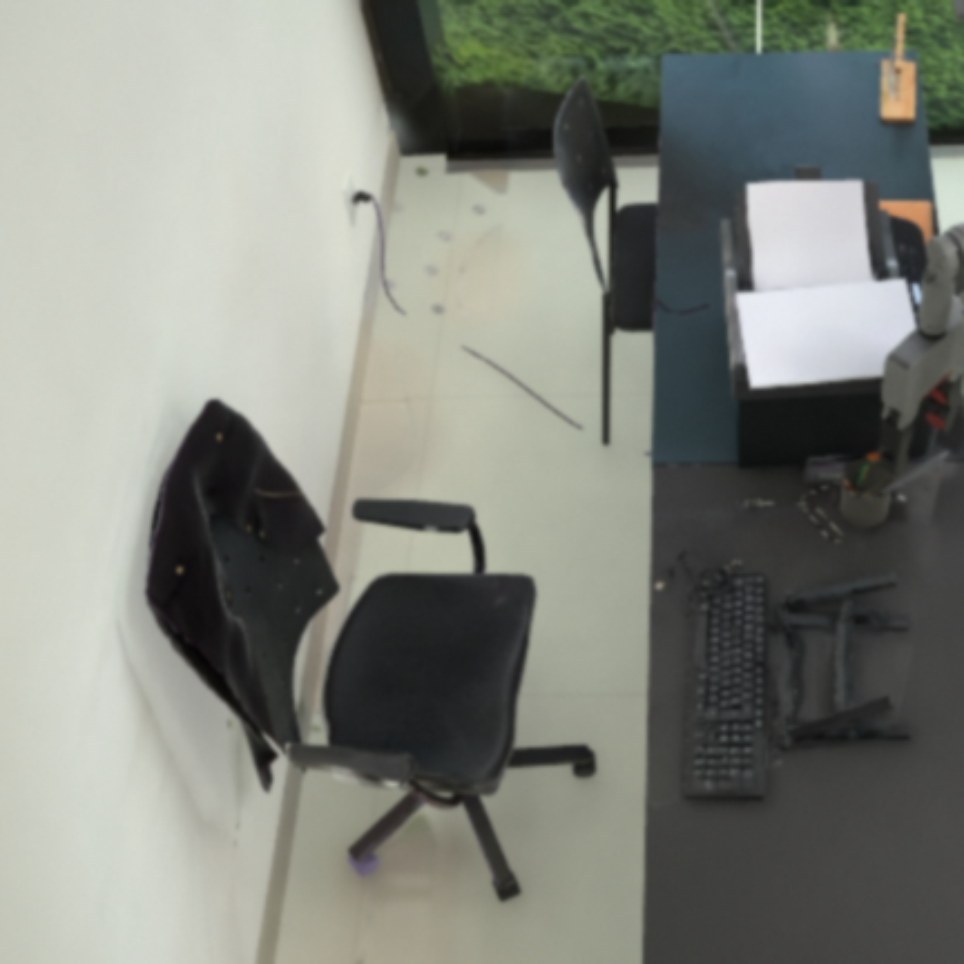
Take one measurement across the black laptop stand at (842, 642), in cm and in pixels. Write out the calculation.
Actual size ~ 26.8 cm
Endpoints: (841, 582), (844, 738)
Size in the image = sqrt((844 - 841)**2 + (738 - 582)**2) = 156 px
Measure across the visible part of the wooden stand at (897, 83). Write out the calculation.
Actual size ~ 23.7 cm
Endpoints: (897, 16), (897, 122)
Size in the image = 122 - 16 = 106 px
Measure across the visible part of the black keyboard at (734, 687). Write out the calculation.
Actual size ~ 13.3 cm
Endpoints: (687, 687), (765, 687)
Size in the image = 765 - 687 = 78 px
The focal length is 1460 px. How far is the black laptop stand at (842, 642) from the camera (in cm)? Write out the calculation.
Distance = focal length * actual size / size in the image = 1460 * 26.8 / 156 = 250.8 cm
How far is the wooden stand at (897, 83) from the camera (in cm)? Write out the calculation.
Distance = focal length * actual size / size in the image = 1460 * 23.7 / 106 = 326.4 cm
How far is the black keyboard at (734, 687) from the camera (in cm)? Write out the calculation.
Distance = focal length * actual size / size in the image = 1460 * 13.3 / 78 = 248.9 cm
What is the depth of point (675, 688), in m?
2.499
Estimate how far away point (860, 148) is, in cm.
325.5
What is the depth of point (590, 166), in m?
3.383
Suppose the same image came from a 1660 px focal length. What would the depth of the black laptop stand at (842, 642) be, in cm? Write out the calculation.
Distance = focal length * actual size / size in the image = 1660 * 26.8 / 156 = 285.2 cm
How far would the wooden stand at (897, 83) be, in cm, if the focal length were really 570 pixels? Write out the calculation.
Distance = focal length * actual size / size in the image = 570 * 23.7 / 106 = 127.4 cm
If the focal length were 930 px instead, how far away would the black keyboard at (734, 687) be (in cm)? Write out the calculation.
Distance = focal length * actual size / size in the image = 930 * 13.3 / 78 = 158.6 cm
